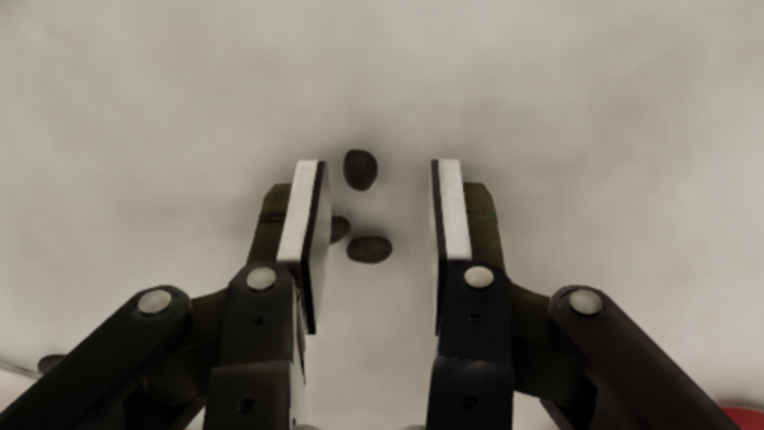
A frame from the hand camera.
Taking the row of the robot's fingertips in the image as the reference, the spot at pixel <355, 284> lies below it.
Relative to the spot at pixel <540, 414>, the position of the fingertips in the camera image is higher.
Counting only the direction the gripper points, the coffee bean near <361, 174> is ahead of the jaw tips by 0.5cm.
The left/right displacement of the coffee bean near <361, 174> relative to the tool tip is 0.4cm left.
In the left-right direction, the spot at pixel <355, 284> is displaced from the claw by 0.8cm left.
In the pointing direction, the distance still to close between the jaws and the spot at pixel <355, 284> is 1.0cm.
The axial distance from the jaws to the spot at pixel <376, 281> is 1.0cm.
